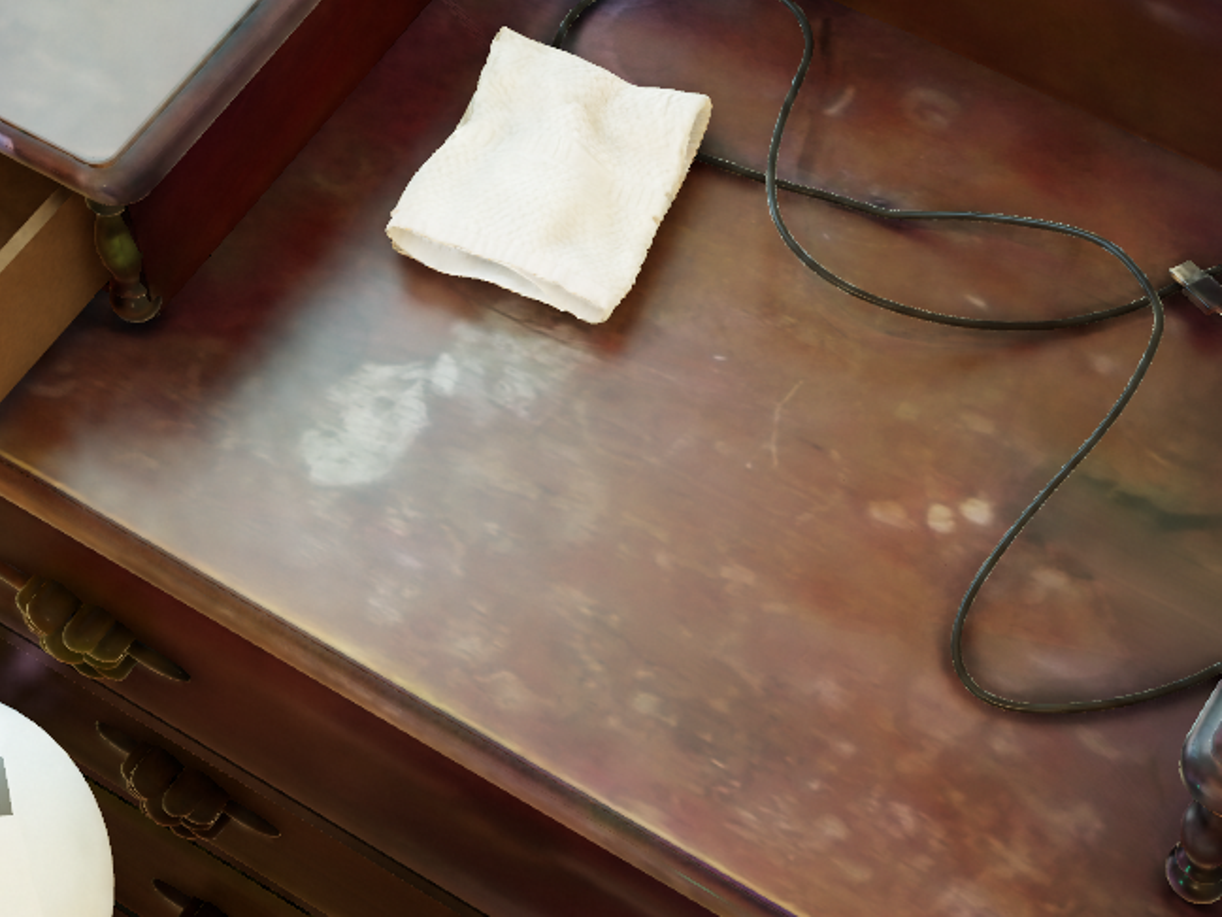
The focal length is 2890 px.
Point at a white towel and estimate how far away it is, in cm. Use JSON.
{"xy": [547, 161], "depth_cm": 138.8}
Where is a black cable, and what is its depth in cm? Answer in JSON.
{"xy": [1185, 278], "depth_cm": 135.8}
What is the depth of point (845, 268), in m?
1.393
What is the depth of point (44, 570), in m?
1.445
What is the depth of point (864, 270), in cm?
139.2
